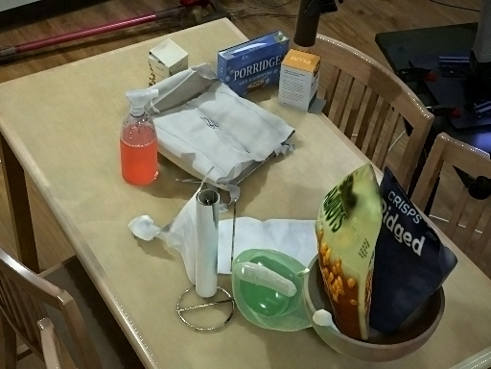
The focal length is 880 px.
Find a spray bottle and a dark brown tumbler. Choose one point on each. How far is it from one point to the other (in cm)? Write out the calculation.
Spray bottle: pixel (132, 134), depth ~ 197.4 cm
Dark brown tumbler: pixel (302, 36), depth ~ 216.3 cm
Difference across the image ~ 46.5 cm
Depth difference = 216.3 - 197.4 = 18.9 cm
Total distance = sqrt(difference across the image**2 + depth difference**2) = sqrt(46.5**2 + 18.9**2) = 50.2 cm
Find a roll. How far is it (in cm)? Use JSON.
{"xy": [191, 221], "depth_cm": 180.9}
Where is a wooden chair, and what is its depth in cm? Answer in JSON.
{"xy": [58, 359], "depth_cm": 160.9}
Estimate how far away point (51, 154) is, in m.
2.145
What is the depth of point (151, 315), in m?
1.814
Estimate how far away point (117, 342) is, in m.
2.160
